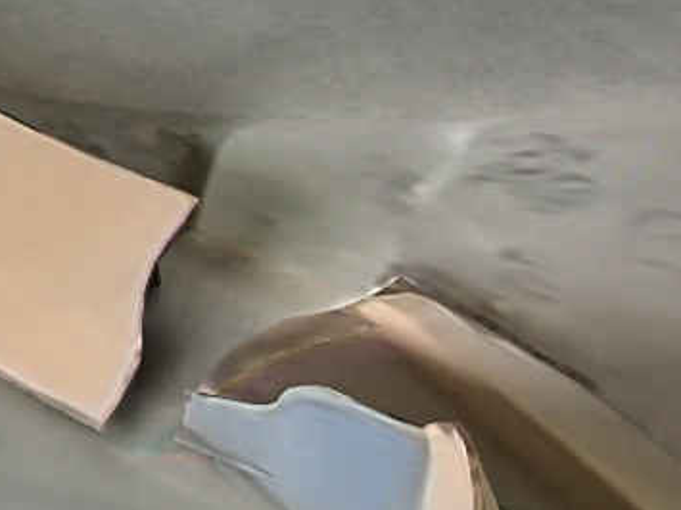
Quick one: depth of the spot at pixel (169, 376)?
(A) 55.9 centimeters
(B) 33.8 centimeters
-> A
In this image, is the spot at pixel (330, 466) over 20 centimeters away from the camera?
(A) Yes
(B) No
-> A
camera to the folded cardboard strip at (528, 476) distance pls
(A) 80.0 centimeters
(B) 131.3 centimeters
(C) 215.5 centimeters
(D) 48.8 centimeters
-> D
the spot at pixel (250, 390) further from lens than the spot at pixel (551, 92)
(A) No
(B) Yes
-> A
